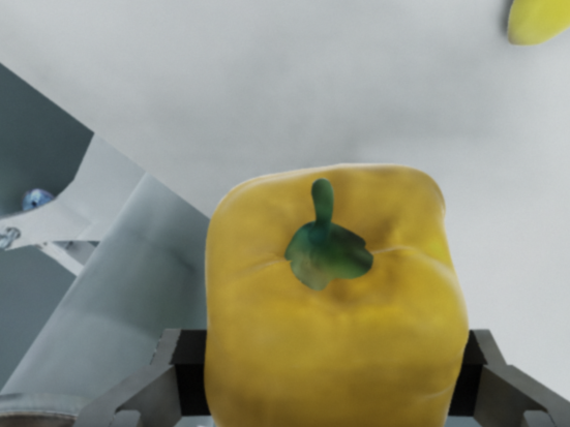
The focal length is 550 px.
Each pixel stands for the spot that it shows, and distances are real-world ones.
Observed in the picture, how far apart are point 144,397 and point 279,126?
15.7 centimetres

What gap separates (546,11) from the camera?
0.208 m

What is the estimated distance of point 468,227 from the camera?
28.0cm

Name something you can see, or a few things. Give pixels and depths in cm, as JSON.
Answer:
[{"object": "yellow bell pepper", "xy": [329, 291], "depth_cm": 12.5}]

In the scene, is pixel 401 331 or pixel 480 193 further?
pixel 480 193

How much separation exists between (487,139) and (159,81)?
0.507 ft

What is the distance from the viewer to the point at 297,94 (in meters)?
0.252

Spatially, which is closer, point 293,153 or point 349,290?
point 349,290

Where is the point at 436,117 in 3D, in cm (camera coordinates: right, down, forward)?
(7.0, -4.5, 25.5)

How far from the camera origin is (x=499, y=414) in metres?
0.134

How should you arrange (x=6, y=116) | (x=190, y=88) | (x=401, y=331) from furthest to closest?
(x=6, y=116) → (x=190, y=88) → (x=401, y=331)

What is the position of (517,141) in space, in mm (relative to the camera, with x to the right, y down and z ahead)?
(111, -34, 258)

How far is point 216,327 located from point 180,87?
0.157 m

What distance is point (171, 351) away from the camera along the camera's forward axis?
144mm

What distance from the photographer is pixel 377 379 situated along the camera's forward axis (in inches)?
4.65

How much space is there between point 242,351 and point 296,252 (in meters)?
0.028

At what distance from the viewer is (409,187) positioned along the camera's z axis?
5.77 inches

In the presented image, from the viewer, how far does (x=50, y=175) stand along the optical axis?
1.094 metres
